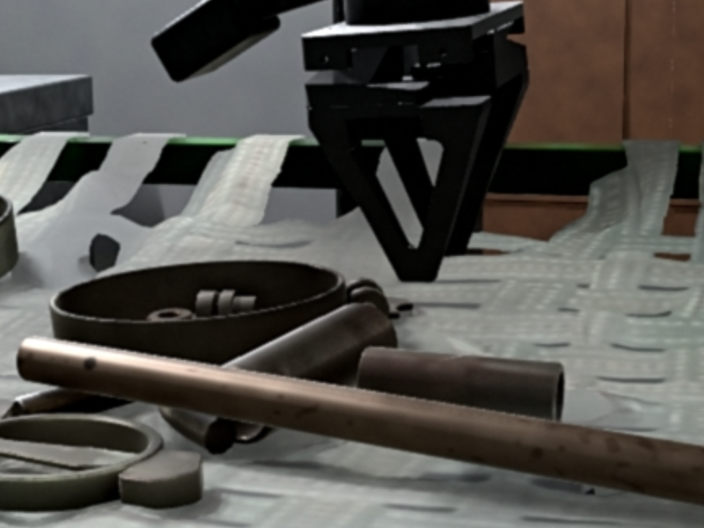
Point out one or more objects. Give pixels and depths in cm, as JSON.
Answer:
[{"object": "long brown metal rod", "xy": [286, 406], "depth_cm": 54.7}]

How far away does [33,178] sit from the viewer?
100.3 cm

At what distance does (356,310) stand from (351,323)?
0.59 inches

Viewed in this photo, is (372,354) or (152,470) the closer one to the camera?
(152,470)

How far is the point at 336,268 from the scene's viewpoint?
81.5 centimetres

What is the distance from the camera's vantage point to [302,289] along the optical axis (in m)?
0.75

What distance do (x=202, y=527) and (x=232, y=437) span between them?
91 mm

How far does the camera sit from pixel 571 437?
1.647 ft

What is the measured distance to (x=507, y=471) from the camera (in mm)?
542

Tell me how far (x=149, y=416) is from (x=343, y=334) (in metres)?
0.09

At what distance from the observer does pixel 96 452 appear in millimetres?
533

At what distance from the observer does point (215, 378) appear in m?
0.56

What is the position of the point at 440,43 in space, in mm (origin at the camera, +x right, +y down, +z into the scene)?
(31, -79, 518)

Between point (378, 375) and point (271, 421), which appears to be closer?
point (271, 421)

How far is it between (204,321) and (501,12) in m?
0.20

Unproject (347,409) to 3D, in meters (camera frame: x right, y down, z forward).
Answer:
(-0.002, 0.054, 0.536)

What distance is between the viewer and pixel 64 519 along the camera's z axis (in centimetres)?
49.1
